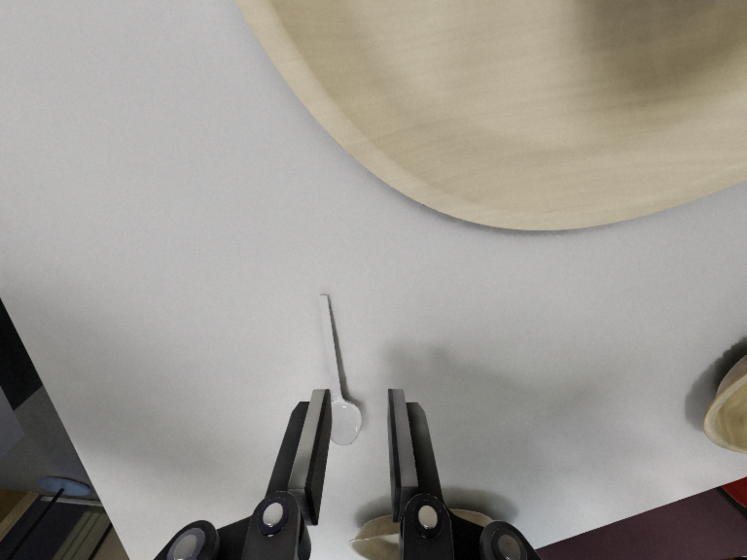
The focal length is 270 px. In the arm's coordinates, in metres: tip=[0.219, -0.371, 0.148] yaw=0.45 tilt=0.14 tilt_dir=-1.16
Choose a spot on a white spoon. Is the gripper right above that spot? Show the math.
White spoon: at (346, 416)
Going straight down, the gripper lands at: (365, 296)
Gap right in the image ≈ -0.020 m
Gap up in the image ≈ -0.137 m
Image right, in the arm's axes = (cos(yaw), sin(yaw)) = (cos(0.45), sin(0.45)) = (0.900, 0.435)
Image up, in the arm's axes = (-sin(yaw), cos(yaw)) = (-0.435, 0.900)
Move = gap right × image right + gap up × image up = -0.020 × (0.900, 0.435) + (-0.137) × (-0.435, 0.900) = (0.042, -0.132) m
Goal = tip + move = (0.219, -0.371) + (0.042, -0.132) = (0.261, -0.503) m
Distance to move = √(0.042² + (-0.132)²) = 0.139 m
Lined up (within 0.02 m)? 0.139 ≥ 0.02, so no
